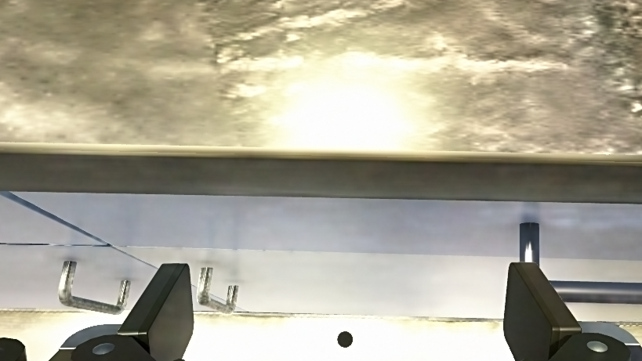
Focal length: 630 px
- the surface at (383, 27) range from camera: 5.4 in.
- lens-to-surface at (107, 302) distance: 28.8 in.
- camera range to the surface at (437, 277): 16.9 in.
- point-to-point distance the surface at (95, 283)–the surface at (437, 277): 11.2 in.
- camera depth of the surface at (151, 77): 5.4 in.
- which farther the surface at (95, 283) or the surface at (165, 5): The surface at (95, 283).
